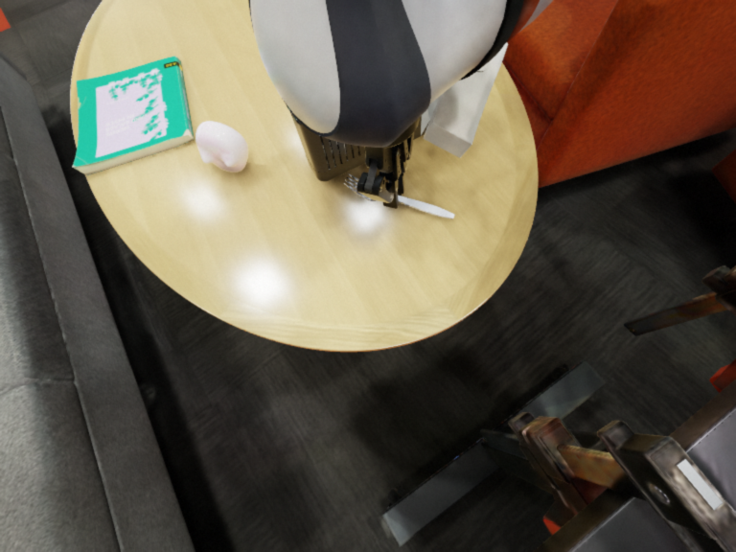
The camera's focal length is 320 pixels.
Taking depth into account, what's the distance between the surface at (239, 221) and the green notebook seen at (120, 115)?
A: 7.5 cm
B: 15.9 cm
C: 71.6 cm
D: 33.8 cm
D
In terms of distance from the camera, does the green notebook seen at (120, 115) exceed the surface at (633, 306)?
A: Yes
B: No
B
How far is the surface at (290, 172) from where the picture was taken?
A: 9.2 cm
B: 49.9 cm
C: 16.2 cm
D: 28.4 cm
B
